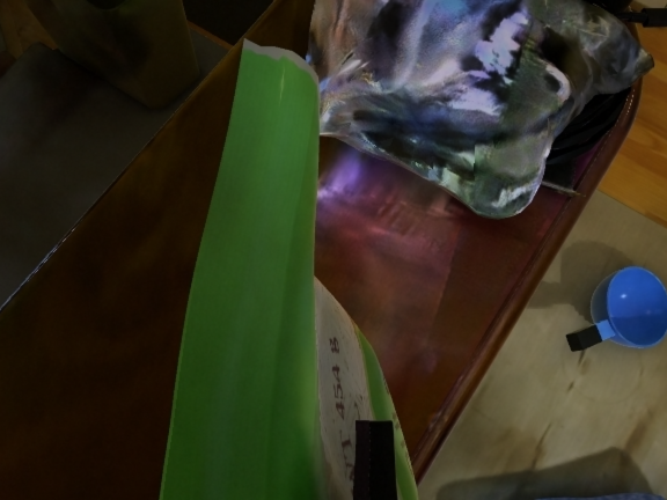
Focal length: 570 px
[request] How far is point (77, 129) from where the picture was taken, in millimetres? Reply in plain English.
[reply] The depth is 1084 mm.
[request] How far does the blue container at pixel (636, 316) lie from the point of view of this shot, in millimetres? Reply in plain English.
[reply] Its depth is about 482 mm.
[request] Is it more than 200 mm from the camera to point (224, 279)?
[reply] No
